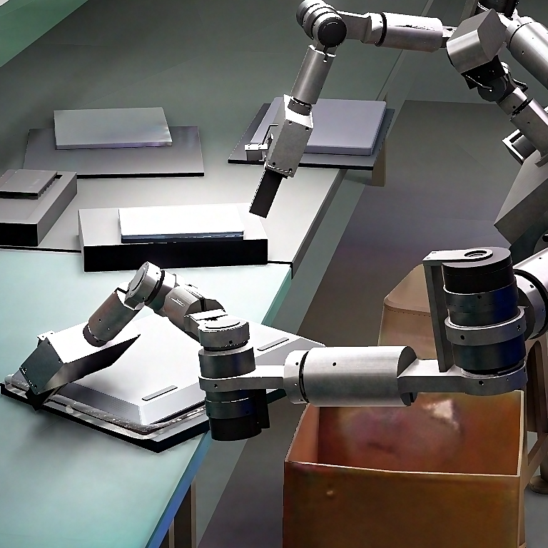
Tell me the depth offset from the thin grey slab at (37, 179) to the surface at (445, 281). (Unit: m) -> -1.51 m.
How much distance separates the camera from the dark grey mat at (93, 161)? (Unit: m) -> 3.87 m.
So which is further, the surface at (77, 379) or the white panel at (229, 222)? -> The white panel at (229, 222).
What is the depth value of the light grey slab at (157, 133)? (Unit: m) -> 4.03 m.
